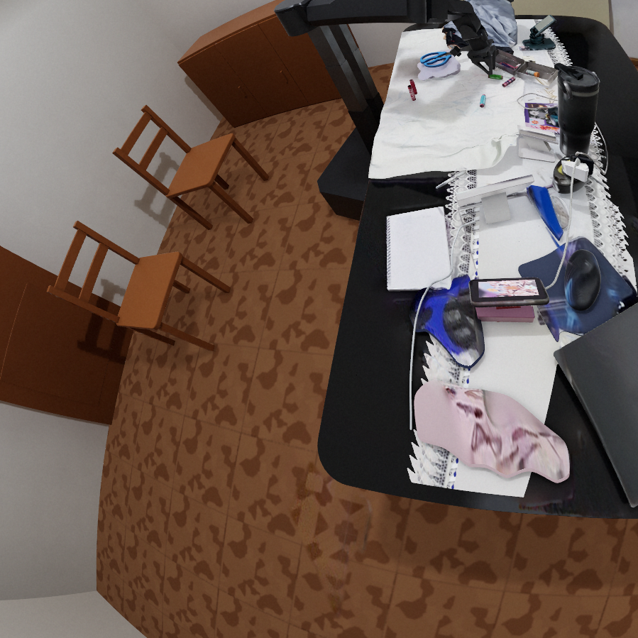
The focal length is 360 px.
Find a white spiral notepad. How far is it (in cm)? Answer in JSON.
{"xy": [413, 255], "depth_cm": 80.1}
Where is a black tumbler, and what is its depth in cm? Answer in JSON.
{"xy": [580, 121], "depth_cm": 61.2}
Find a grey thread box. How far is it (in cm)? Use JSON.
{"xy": [502, 57], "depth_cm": 89.3}
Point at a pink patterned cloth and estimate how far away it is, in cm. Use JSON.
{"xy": [466, 419], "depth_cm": 63.9}
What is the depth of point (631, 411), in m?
0.52
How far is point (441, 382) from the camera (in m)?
0.69
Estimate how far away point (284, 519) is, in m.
1.48
